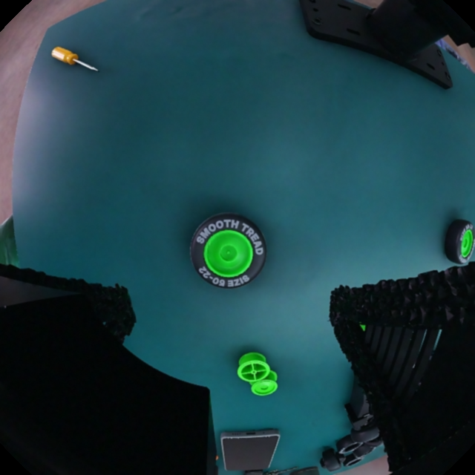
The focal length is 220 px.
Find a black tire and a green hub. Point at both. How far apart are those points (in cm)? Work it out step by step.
Black tire: at (260, 251), depth ≈ 13.5 cm
Green hub: at (228, 246), depth ≈ 14.0 cm
Difference in the image plane ≈ 2.0 cm
Depth difference = 14.0 - 13.5 = 0.5 cm
Distance = √(difference in the image plane² + depth difference²) = √(2.0² + 0.5²) = 2.1 cm
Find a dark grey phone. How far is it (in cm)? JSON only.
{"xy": [259, 452], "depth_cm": 20.5}
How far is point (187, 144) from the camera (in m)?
0.14
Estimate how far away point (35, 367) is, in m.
0.008
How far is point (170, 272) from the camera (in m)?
0.16
